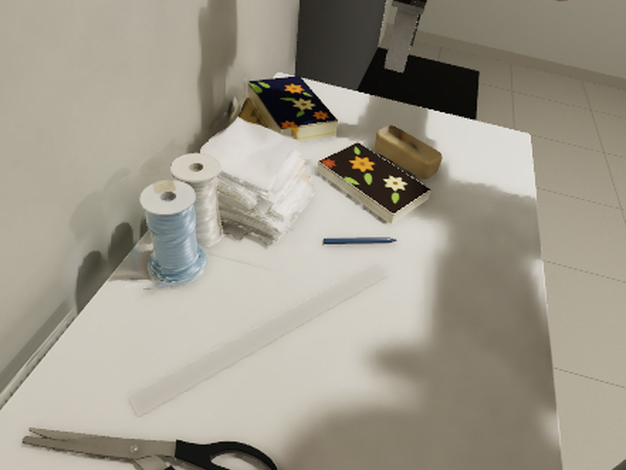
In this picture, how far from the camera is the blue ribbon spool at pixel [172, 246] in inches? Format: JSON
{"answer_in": 20.7}
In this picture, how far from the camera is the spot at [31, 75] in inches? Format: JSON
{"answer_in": 16.8}
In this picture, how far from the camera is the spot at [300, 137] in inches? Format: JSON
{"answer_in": 30.5}
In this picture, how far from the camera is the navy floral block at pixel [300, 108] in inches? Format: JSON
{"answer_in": 31.4}
